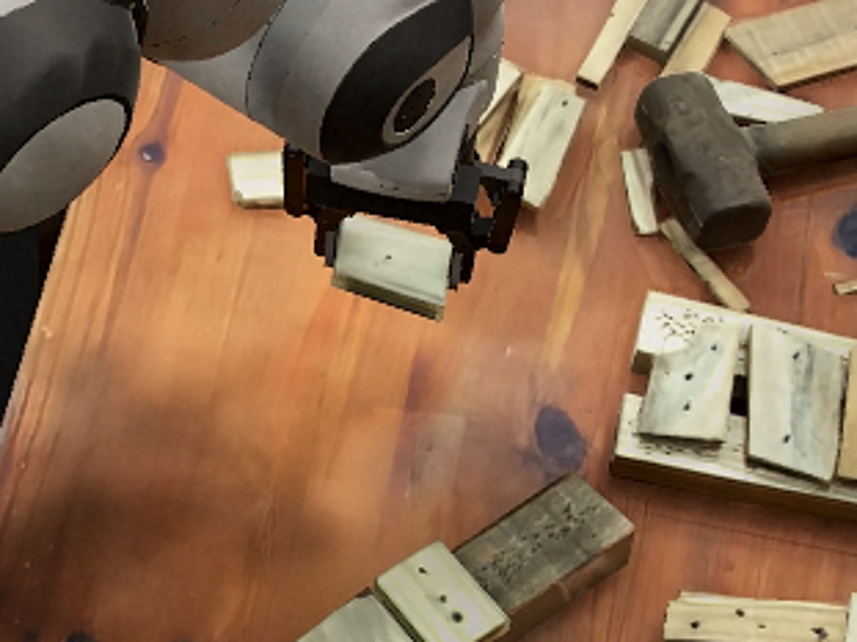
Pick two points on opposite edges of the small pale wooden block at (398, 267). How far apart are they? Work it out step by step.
Real span ≈ 6.7 cm
Edge pixels: (339, 250), (448, 282)
Span in pixels = sqrt((448 - 339)^2 + (282 - 250)^2) = 114 px
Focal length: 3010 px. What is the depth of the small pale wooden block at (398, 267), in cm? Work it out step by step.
Distance from the camera = focal length * real span / span in pixels = 3010 * 6.7 / 114 = 176.9 cm
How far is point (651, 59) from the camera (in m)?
1.965
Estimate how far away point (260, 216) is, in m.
1.863
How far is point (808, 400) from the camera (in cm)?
179.1
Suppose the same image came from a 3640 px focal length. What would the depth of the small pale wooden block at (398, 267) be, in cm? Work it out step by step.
Distance from the camera = focal length * real span / span in pixels = 3640 * 6.7 / 114 = 213.9 cm
